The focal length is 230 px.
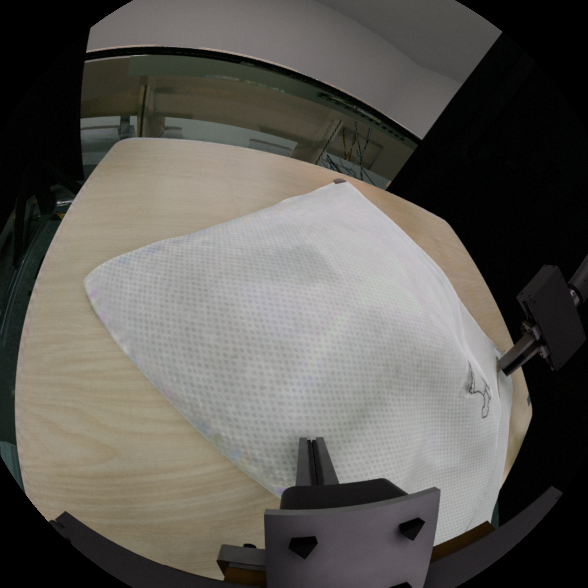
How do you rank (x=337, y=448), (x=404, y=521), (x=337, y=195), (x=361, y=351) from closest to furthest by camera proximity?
(x=404, y=521)
(x=337, y=448)
(x=361, y=351)
(x=337, y=195)

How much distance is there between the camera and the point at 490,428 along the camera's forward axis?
0.487 ft

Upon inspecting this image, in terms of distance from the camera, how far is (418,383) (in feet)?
0.507

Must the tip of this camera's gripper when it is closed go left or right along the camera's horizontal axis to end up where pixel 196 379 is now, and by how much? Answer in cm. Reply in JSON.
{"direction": "left", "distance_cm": 6.3}

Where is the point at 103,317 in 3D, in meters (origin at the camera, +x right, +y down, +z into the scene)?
(-0.123, 0.015, 0.113)

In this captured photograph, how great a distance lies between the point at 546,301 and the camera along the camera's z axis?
0.195m

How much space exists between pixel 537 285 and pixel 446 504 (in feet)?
1.048

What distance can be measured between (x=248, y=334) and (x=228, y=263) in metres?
0.055

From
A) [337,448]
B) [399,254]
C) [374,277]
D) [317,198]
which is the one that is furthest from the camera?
[317,198]

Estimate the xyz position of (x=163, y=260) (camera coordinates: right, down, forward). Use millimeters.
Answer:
(-94, -24, 147)

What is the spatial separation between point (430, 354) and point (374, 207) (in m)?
0.238

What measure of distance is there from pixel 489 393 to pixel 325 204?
28.7 centimetres

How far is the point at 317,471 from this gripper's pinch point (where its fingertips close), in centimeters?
3.1

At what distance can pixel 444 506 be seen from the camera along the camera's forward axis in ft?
0.389

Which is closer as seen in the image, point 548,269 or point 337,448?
point 337,448

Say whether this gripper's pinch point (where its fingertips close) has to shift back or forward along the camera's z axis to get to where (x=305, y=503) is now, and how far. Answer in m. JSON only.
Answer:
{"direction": "back", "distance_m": 0.079}

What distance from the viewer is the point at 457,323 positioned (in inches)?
8.60

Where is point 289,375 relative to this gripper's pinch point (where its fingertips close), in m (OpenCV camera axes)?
(-0.012, -0.043, 0.020)

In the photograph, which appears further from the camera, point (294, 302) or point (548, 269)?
point (548, 269)

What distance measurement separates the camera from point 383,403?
142 millimetres

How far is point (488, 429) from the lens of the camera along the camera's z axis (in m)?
0.148

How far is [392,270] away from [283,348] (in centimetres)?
12.6

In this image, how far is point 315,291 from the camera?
158 millimetres

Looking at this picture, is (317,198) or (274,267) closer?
(274,267)

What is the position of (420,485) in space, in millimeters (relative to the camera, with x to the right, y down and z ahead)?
(110, 167, 130)

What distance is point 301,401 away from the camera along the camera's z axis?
123 millimetres

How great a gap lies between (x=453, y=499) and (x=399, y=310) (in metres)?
0.208
